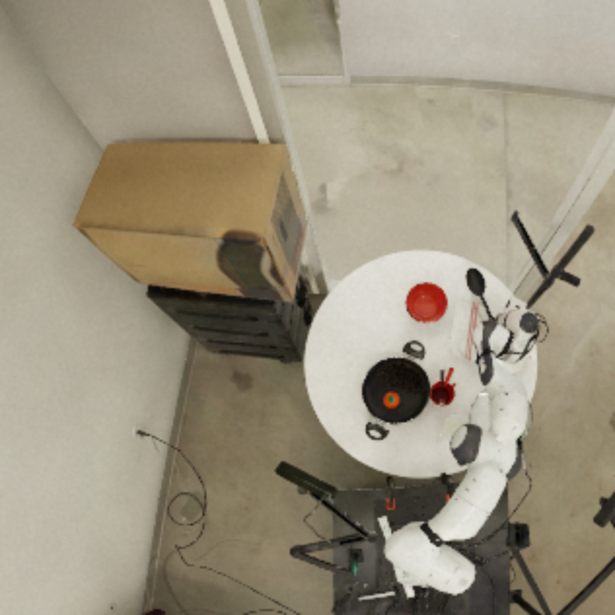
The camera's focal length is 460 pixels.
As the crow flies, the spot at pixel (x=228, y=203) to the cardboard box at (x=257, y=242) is 16 centimeters.
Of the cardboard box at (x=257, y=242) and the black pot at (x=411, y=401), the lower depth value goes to the cardboard box.
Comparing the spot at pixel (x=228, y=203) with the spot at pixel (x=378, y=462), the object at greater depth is the spot at pixel (x=378, y=462).
